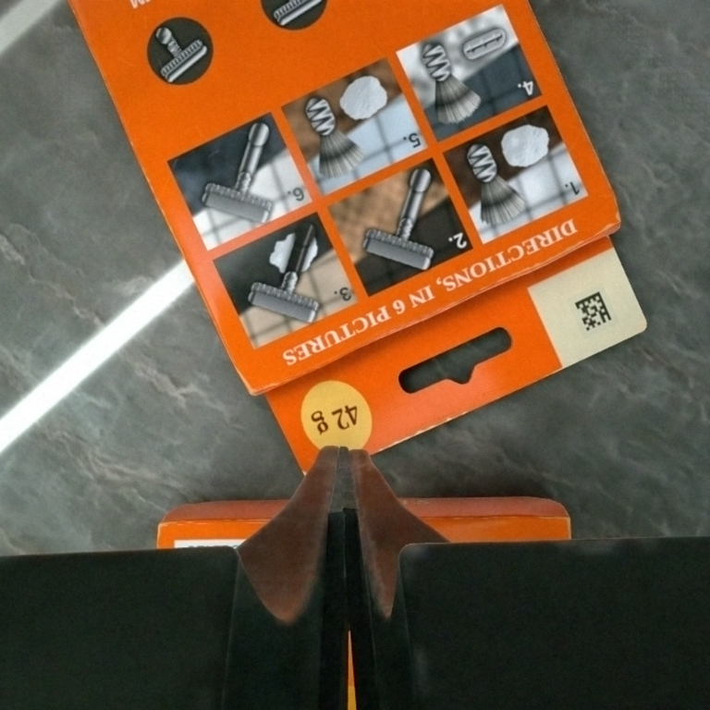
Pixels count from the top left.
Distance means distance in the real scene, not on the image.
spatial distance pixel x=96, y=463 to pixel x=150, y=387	0.026 meters
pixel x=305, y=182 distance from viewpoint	0.180 meters
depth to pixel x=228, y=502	0.203 meters
